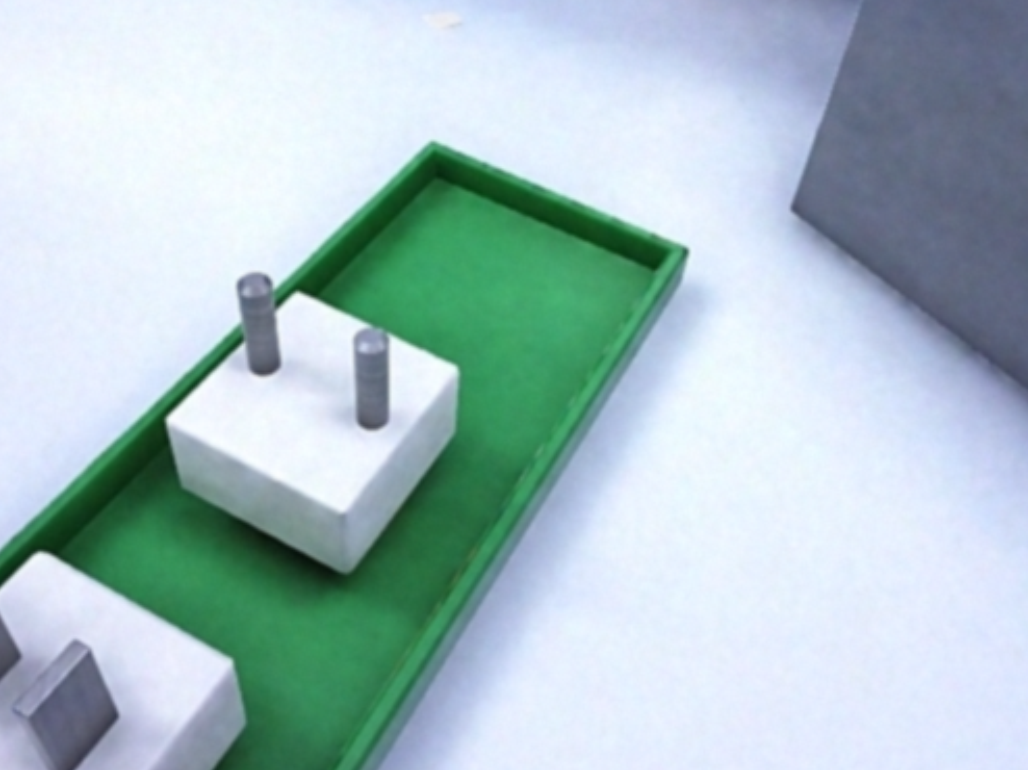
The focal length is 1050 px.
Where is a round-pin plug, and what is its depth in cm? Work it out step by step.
Location: (338, 448)
Edges: (214, 372), (420, 480)
Size in pixels = √((420 - 214)² + (480 - 372)²) = 233 px
Actual size ≈ 2.9 cm
Distance = focal length · actual size / size in pixels = 1050 · 2.9 / 233 = 13.1 cm
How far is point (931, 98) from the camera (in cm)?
16.9
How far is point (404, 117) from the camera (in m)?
0.211
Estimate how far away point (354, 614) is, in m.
0.132
